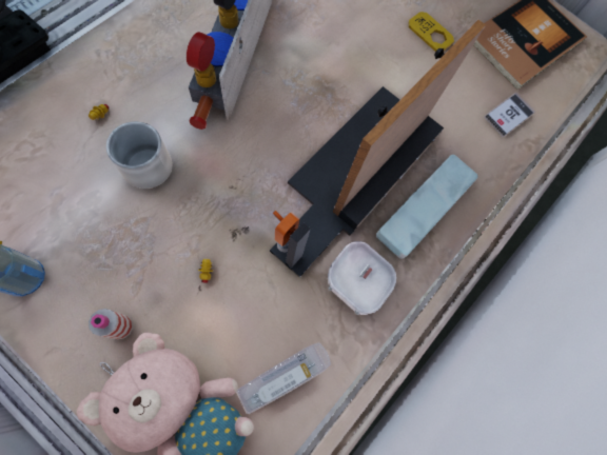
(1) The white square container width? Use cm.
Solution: 9.1 cm
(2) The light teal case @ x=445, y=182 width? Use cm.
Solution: 5.7 cm
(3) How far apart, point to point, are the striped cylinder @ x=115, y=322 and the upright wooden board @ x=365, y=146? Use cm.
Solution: 36.7 cm
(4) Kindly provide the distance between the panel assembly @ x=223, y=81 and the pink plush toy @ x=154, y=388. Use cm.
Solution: 41.4 cm
